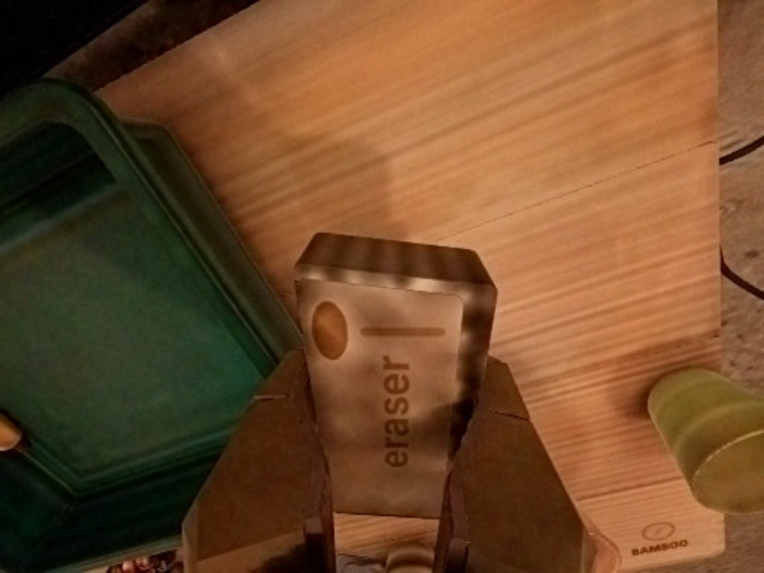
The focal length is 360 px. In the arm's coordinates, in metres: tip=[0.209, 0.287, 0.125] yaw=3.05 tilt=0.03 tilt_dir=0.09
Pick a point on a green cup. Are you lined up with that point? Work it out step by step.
Green cup: at (716, 470)
Where the gripper would land: (393, 278)
Offset right in the image ≈ 0.232 m
Offset up in the image ≈ -0.126 m
Image right, in the arm's axes = (cos(yaw), sin(yaw)) = (cos(3.05), sin(3.05)) = (-0.996, 0.091)
Image up, in the arm's axes = (-sin(yaw), cos(yaw)) = (-0.091, -0.996)
Move = offset right × image right + offset up × image up = 0.232 × (-0.996, 0.091) + (-0.126) × (-0.091, -0.996) = (-0.220, 0.147) m
Goal = tip + move = (0.209, 0.287) + (-0.220, 0.147) = (-0.011, 0.434) m
Distance to move = √((-0.220)² + 0.147²) = 0.265 m
Lined up (within 0.02 m)? 0.265 ≥ 0.02, so no
